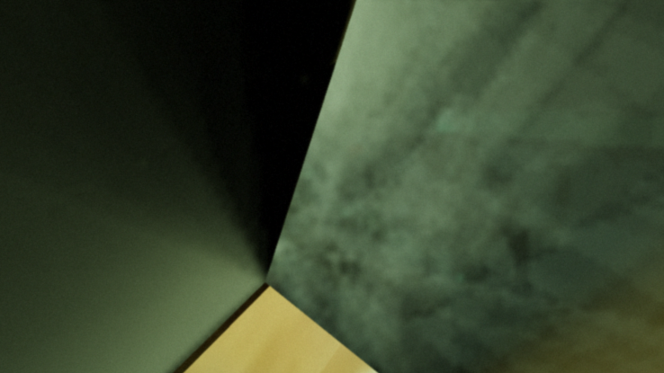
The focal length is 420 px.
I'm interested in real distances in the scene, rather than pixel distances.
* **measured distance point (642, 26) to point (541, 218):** 0.65 metres
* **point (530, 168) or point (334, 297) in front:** point (530, 168)
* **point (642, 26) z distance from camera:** 1.04 metres
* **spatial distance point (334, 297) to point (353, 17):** 1.50 metres
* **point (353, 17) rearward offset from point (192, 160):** 0.30 metres
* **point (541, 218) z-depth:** 1.44 metres
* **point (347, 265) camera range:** 2.14 metres
